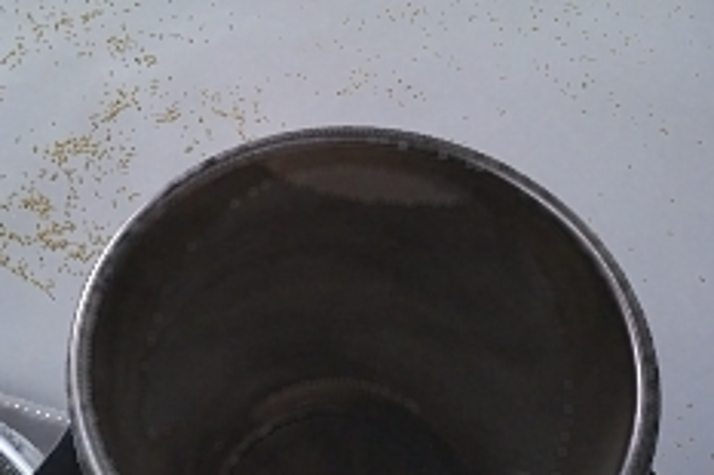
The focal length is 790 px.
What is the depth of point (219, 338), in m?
0.138
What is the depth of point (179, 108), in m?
0.369
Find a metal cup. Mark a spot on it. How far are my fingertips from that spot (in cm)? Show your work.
Where the fingertips would meet: at (336, 439), depth ≈ 14.3 cm
Metal cup: at (445, 430), depth ≈ 15.5 cm
Forward = object depth - fingertip depth = 15.5 - 14.3 = 1.2 cm
Right of the fingertips ≈ 2.2 cm
Down from the fingertips ≈ 0.1 cm
Distance = √(forward² + right² + down²) = √(1.2² + 2.2² + 0.1²) = 2.5 cm
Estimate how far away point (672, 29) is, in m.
0.410
